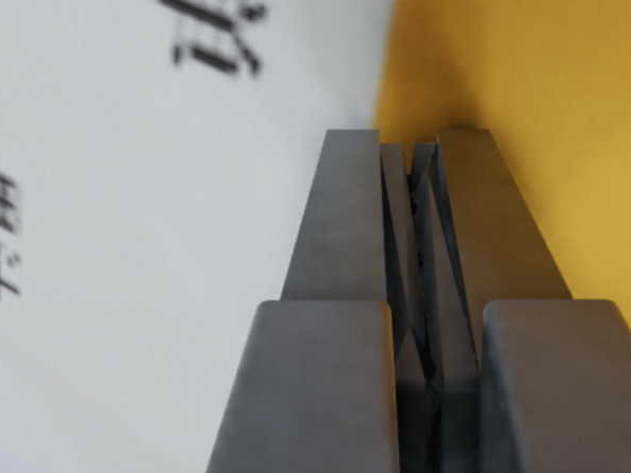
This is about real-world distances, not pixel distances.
> How far is it from the spot at pixel column 152, row 348 over to the spot at pixel column 230, row 23?
About 43mm.
> Estimate depth: the spot at pixel column 123, row 465.
About 156mm.
> Find the depth of the spot at pixel column 230, row 23.
About 118mm.
> the spot at pixel column 178, row 400 or the spot at pixel column 543, row 161 nearer to camera
The spot at pixel column 543, row 161.
> Guess how far the spot at pixel column 178, row 173 is from the lens.
About 130mm.
> What's the z-distance of the spot at pixel column 152, row 348 from the camera?
About 144mm.
> Measure the spot at pixel column 123, row 465 to the spot at pixel column 147, row 455, straight line.
About 5mm.
> Find the depth of the spot at pixel column 147, row 455.
About 152mm.
